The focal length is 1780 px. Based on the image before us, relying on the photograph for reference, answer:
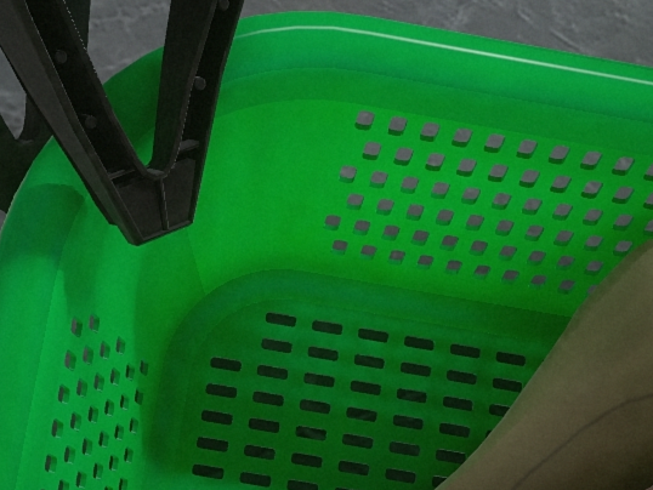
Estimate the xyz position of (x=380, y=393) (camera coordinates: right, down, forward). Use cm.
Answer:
(1.4, 3.8, 45.2)

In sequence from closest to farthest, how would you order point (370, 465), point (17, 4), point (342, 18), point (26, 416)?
1. point (17, 4)
2. point (26, 416)
3. point (342, 18)
4. point (370, 465)

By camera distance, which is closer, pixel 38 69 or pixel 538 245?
pixel 38 69

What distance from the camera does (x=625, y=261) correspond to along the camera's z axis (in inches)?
15.87

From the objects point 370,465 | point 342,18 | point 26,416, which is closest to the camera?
point 26,416

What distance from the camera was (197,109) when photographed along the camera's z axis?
0.358 m

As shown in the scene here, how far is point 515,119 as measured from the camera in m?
0.380

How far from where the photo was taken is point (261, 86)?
373 millimetres

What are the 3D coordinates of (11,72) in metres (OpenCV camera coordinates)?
(-0.083, -0.045, 0.465)

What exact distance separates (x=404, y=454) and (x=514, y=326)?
0.142 feet

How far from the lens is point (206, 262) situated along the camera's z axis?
0.436 metres

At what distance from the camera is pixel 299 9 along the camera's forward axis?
477 millimetres

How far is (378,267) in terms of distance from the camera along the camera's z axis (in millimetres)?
449

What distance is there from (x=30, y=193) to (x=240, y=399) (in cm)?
11.0

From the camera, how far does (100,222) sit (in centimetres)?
37.0

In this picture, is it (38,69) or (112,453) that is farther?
(112,453)

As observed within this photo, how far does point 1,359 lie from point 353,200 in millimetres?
143

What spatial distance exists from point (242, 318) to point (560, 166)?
0.328 ft

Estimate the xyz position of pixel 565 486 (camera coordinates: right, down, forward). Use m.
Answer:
(0.056, 0.057, 0.422)

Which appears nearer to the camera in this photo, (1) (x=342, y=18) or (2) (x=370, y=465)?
(1) (x=342, y=18)

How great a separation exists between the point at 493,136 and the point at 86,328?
144 mm

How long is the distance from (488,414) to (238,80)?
12.9 cm

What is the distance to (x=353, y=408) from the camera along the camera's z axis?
0.456 m
